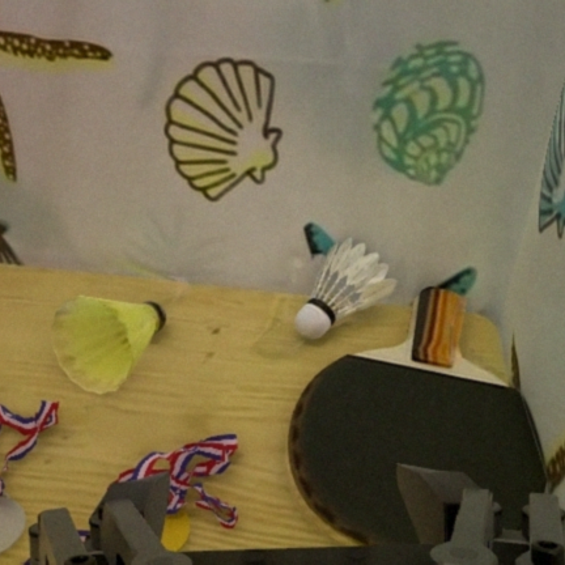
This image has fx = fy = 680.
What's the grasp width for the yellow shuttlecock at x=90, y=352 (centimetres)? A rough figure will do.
Around 7 cm, I'd say.
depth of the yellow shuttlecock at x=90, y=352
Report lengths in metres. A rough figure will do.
Depth: 0.50 m.
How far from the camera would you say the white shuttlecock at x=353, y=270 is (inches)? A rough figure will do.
Roughly 21 in from the viewpoint.
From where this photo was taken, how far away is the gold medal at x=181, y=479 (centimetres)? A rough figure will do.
Close to 42 cm.
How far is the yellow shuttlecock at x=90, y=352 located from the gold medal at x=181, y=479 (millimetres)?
Close to 131 mm.
